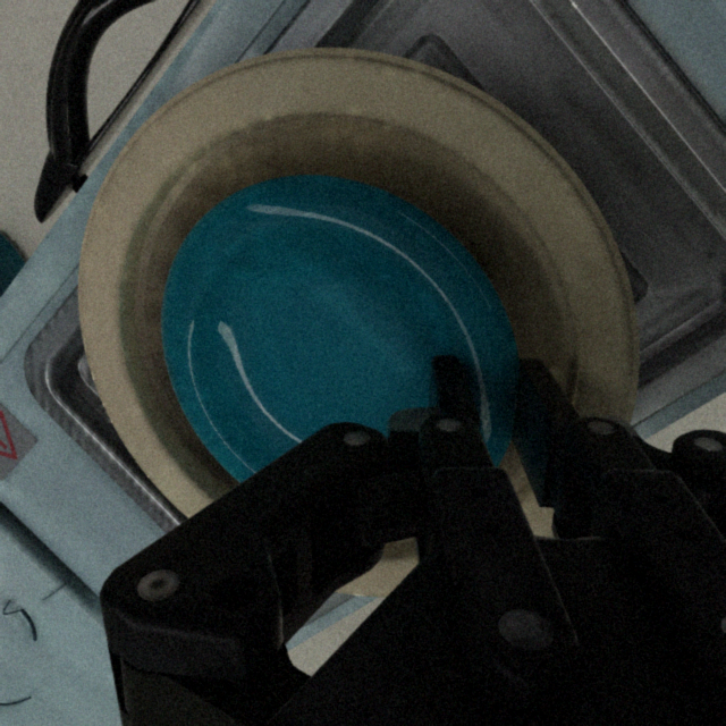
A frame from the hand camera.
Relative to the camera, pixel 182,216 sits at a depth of 19.5 cm.
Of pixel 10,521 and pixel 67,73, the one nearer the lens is pixel 67,73.
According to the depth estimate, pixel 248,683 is 8.3 cm from the camera.
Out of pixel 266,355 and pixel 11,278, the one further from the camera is pixel 11,278.
